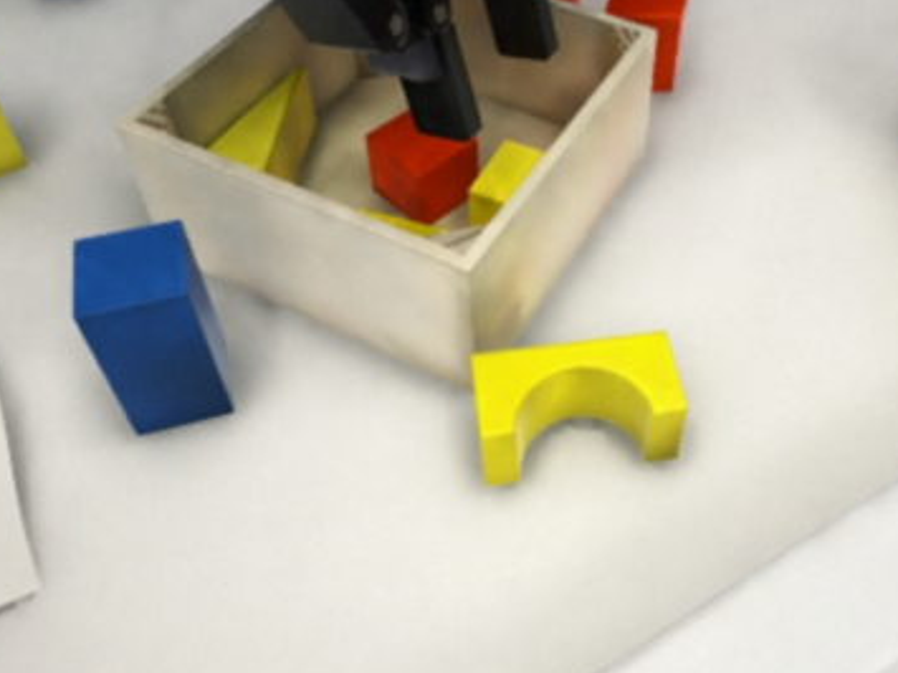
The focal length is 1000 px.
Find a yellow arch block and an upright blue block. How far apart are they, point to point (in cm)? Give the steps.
Yellow arch block: at (600, 373), depth ≈ 29.7 cm
Upright blue block: at (175, 355), depth ≈ 28.7 cm
Gap across the image ≈ 12.3 cm
Depth gap = 29.7 − 28.7 = 1.0 cm
Distance = √(gap across the image² + depth gap²) = √(12.3² + 1.0²) = 12.3 cm
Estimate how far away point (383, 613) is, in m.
0.274
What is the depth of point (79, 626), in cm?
26.9
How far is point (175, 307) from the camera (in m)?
0.274
